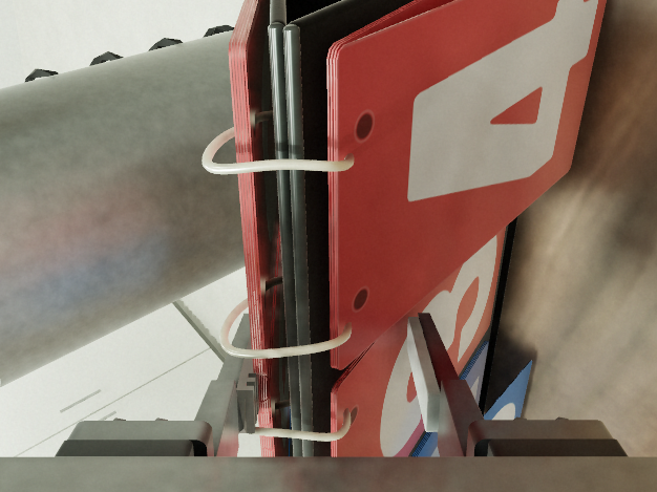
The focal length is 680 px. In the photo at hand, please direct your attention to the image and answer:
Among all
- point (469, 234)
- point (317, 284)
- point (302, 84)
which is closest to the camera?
point (302, 84)

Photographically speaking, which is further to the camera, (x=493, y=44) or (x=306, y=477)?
(x=493, y=44)

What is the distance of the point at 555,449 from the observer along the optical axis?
12.0 cm

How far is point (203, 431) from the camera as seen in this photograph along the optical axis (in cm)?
12.5

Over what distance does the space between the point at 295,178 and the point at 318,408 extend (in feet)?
0.235

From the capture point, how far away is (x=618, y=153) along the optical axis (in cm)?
24.5

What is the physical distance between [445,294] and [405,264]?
63 millimetres

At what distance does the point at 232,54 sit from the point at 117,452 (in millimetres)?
74

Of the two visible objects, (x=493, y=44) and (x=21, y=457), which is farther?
(x=493, y=44)

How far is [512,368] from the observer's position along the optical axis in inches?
12.98

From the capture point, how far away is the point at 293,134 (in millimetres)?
130

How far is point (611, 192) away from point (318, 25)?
6.61 inches

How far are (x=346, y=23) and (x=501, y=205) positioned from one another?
0.099 m

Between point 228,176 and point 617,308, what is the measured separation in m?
0.227

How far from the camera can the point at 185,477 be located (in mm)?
109

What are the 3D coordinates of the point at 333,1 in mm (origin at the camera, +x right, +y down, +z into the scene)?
(2, -92, 257)

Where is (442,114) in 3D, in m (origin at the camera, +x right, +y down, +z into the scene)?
(0.027, -0.031, 0.162)

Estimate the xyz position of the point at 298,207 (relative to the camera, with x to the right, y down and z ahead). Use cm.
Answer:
(-0.6, -0.8, 13.9)

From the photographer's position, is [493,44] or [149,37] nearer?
[493,44]

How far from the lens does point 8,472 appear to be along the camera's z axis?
4.34 inches

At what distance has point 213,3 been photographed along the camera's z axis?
170.6 centimetres

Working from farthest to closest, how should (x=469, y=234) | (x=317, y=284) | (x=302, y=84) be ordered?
(x=469, y=234) > (x=317, y=284) > (x=302, y=84)

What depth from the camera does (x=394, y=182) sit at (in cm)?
15.6
